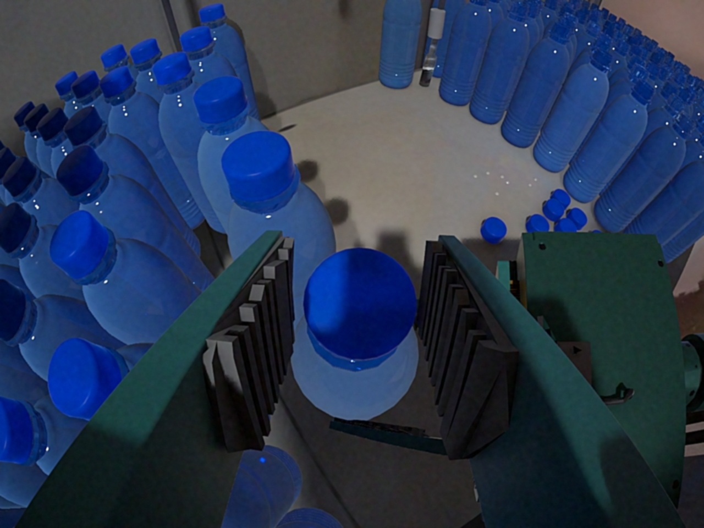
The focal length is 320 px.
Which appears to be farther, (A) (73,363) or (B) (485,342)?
(A) (73,363)

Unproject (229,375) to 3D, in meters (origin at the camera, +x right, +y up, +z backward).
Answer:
(-0.015, -0.014, -0.037)

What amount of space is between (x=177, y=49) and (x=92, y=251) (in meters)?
0.294

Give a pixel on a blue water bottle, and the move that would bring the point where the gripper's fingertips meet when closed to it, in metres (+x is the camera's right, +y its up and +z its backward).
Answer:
(581, 91), offset (0.275, 0.212, -0.197)

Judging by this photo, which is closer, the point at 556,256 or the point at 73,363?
the point at 73,363

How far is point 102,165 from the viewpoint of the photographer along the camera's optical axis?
0.136 m

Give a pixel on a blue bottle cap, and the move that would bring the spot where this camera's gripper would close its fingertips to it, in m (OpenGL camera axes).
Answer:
(380, 313), offset (0.005, -0.008, 0.003)

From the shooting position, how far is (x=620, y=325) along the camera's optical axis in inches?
4.34

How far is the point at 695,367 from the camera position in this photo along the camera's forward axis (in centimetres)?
8.4

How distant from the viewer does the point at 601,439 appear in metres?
0.020

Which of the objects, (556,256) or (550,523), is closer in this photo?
(550,523)

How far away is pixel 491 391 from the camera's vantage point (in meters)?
0.035

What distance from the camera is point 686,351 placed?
0.092 meters

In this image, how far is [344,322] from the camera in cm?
7.4

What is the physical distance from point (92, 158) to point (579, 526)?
0.209m

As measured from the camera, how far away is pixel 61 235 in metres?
0.097

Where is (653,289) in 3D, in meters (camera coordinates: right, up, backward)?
(0.152, -0.013, -0.110)

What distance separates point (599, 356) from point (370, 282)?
11.7cm
